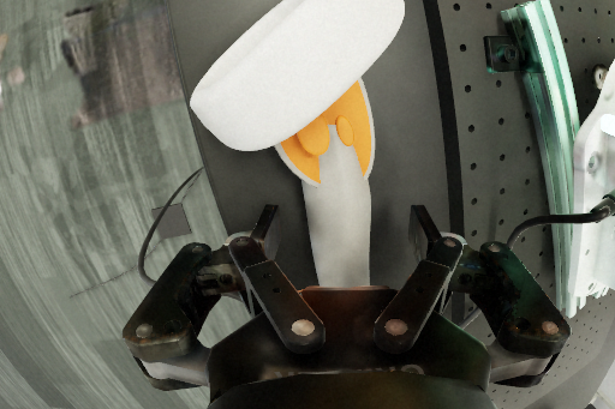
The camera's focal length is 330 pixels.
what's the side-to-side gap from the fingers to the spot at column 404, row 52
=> right 4 cm
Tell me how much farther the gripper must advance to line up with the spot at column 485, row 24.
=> 3 cm
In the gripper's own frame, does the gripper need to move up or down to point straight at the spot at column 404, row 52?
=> up
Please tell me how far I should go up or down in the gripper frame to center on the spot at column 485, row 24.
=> up 11 cm
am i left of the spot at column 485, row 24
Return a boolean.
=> true
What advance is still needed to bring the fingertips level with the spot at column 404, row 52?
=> 3 cm
